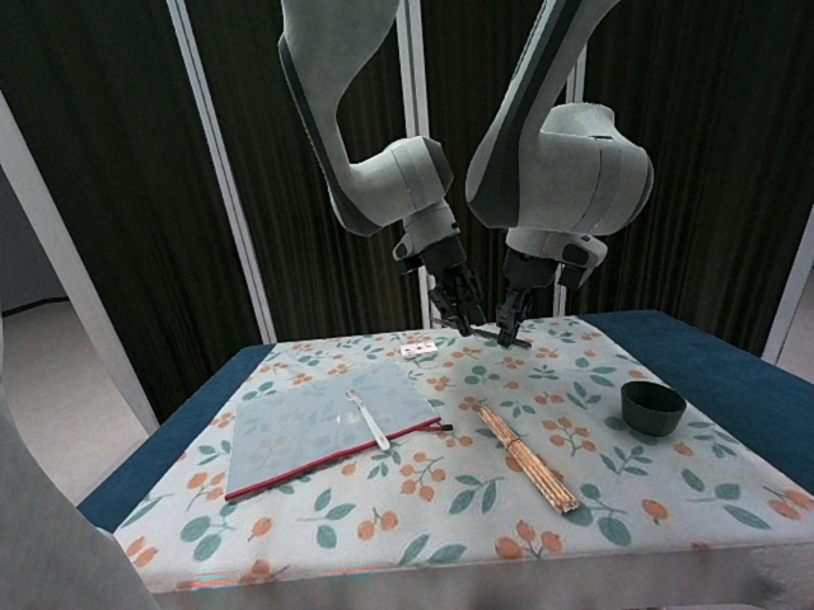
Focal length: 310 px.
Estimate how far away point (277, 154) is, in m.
0.898
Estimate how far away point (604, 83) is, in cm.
99.4
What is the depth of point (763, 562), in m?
0.326
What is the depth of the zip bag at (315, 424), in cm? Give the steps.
Real size ≈ 33.8 cm
Edges: (230, 452), (420, 392)
Apparent size = √((420 - 230)² + (452 - 392)²) = 199 px
Depth = focal length · real size / apparent size = 310 · 33.8 / 199 = 52.7 cm
